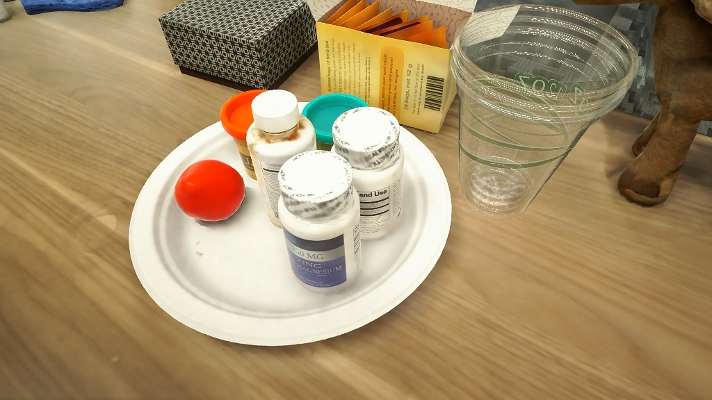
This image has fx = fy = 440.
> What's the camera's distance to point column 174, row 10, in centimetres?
about 41.0 centimetres
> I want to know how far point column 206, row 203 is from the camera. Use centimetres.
about 28.5 centimetres
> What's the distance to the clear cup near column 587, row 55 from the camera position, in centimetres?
about 26.3 centimetres
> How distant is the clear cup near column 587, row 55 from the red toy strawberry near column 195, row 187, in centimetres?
about 25.6 centimetres
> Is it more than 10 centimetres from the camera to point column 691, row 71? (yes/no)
yes
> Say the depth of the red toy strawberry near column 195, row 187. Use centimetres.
about 27.7 centimetres
